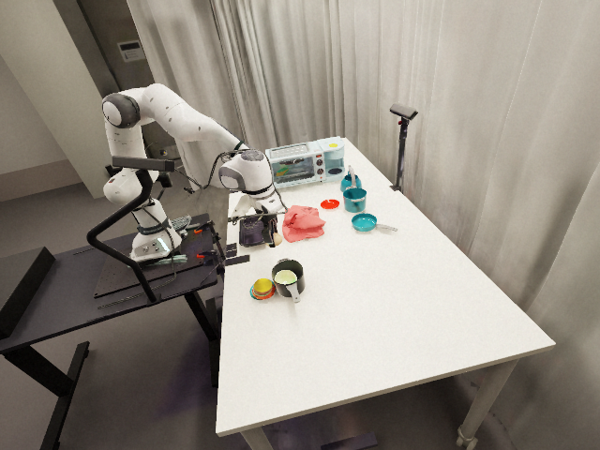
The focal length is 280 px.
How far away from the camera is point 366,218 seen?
1323 millimetres

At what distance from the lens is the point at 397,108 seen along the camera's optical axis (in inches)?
51.70

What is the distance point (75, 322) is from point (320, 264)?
3.177 feet

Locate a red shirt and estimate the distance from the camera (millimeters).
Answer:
[297, 220], 1271 millimeters

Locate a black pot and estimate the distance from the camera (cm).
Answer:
(286,262), 104.6 cm

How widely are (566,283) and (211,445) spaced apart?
5.197ft

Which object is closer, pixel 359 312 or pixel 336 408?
pixel 359 312

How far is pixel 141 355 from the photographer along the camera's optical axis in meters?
1.807

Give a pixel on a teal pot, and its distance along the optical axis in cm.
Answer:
(351,203), 134.8 cm

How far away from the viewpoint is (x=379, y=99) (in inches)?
83.91

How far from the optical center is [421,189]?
58.87 inches

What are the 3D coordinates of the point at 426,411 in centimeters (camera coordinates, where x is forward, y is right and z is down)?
(134.7, 60.2, 88.9)

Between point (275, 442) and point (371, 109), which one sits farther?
point (371, 109)

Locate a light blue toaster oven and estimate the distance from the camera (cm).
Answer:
[314,165], 158.1 cm

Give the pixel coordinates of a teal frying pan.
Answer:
(364,220)

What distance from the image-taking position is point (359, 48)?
2153mm

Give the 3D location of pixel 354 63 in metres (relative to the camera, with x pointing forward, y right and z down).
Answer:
(2.315, 0.450, -1.327)

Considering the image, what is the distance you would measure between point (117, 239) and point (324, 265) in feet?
3.809

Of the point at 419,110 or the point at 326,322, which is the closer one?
the point at 326,322

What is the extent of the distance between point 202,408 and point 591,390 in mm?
1595

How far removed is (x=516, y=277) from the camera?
3.223ft

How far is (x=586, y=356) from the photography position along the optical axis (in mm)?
795
